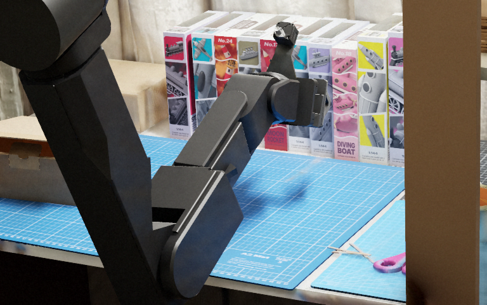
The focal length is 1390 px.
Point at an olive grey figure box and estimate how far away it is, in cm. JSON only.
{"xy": [251, 59], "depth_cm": 217.5}
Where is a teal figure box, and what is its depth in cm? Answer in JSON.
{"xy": [207, 79], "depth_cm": 222.1}
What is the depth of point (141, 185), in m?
1.566
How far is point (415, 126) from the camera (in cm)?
155.2
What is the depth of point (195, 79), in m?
2.231
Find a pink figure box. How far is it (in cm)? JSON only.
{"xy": [344, 95], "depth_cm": 210.6}
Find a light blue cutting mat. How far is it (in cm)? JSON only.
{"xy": [354, 267], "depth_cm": 175.3}
